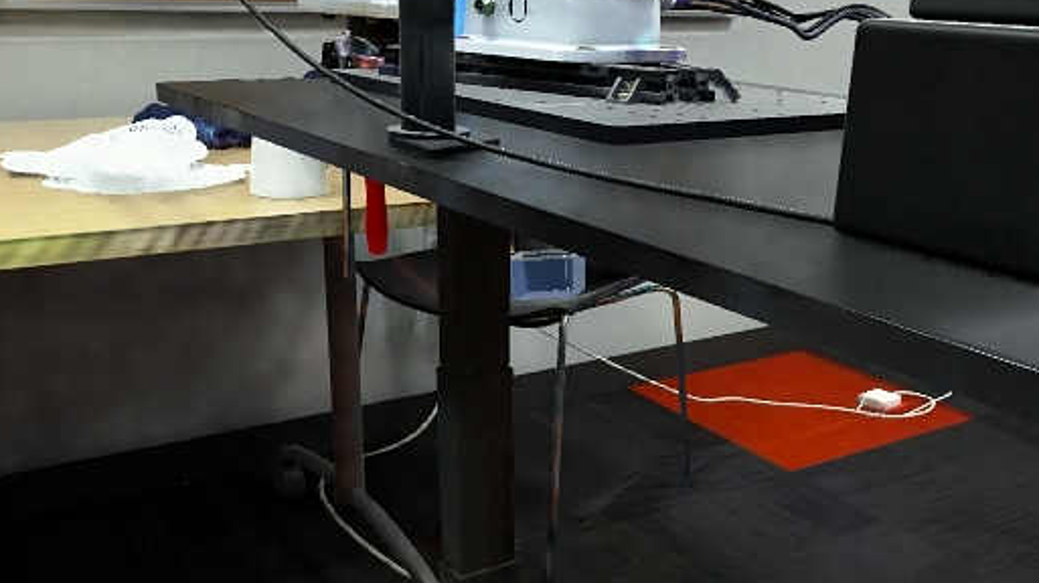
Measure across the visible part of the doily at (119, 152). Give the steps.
Physical span ≈ 23.4 cm
Opposite edges: (20, 167), (199, 141)
Span in the image = √((199 − 20)² + (167 − 141)²) = 181 px
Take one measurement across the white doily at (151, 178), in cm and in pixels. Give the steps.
Physical span ≈ 23.9 cm
Opposite edges: (51, 187), (244, 171)
Span in the image = √((244 − 51)² + (187 − 171)²) = 194 px
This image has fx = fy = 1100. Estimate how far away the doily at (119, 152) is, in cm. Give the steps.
Depth = focal length × physical span / span in the image = 1100 × 23.4 / 181 = 142.2 cm
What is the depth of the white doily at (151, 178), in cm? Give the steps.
Depth = focal length × physical span / span in the image = 1100 × 23.9 / 194 = 135.5 cm
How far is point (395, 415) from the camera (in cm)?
250.8
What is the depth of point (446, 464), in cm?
123.5
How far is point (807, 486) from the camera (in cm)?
233.3
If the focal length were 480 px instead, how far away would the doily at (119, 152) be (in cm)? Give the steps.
Depth = focal length × physical span / span in the image = 480 × 23.4 / 181 = 62.1 cm
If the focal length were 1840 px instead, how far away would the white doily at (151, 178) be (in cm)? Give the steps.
Depth = focal length × physical span / span in the image = 1840 × 23.9 / 194 = 226.7 cm
